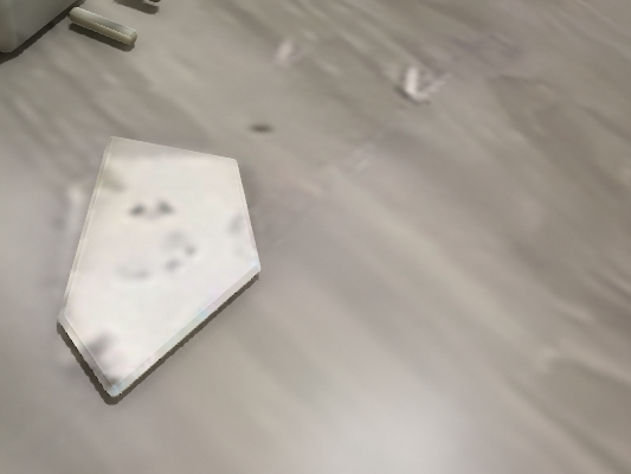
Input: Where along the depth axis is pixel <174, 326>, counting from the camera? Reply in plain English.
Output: Depth: 161 mm.
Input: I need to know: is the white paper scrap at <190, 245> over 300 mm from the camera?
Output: no
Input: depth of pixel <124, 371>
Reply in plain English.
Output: 153 mm from the camera.
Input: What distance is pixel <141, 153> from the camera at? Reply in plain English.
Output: 190 mm, roughly.
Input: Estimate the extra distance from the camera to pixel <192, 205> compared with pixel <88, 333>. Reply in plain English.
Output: 25 mm.
